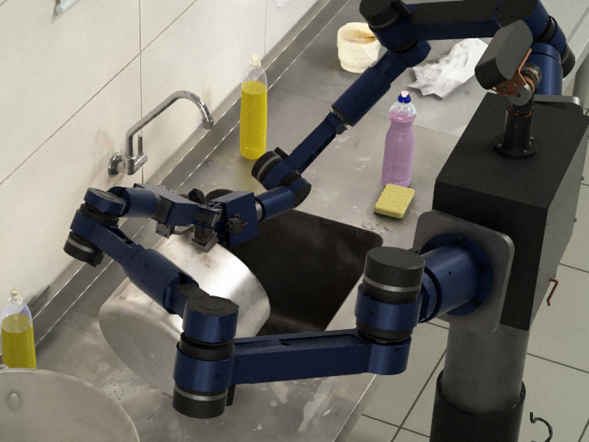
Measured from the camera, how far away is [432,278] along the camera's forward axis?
8.188 ft

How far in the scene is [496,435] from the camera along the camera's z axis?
2.994m

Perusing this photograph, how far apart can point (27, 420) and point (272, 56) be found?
1346 mm

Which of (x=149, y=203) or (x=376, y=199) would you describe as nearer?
(x=149, y=203)

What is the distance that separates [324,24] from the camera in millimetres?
4178

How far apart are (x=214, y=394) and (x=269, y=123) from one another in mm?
1565

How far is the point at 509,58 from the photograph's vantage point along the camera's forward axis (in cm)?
260.9

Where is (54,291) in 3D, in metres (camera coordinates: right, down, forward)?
(-0.452, 0.132, 3.208)

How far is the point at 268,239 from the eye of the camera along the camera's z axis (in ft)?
11.908

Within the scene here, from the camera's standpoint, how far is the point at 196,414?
2.324 meters

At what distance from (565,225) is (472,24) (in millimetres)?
452

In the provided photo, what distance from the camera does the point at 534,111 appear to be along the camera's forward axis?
2817 mm

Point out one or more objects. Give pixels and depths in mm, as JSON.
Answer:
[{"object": "yellow detergent bottle", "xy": [251, 118], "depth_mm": 3630}, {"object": "pink-purple liquid bottle", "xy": [394, 173], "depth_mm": 3601}, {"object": "yellow sponge", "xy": [396, 195], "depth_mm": 3576}, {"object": "chrome wall tap spout", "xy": [128, 143], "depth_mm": 3281}]

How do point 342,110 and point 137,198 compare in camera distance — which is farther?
point 342,110

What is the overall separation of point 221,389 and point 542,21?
1.057 metres

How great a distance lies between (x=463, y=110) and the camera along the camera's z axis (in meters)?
3.900

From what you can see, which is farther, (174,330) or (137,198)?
(174,330)

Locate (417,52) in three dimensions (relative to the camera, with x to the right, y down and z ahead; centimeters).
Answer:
(23.3, -31.9, 323.4)
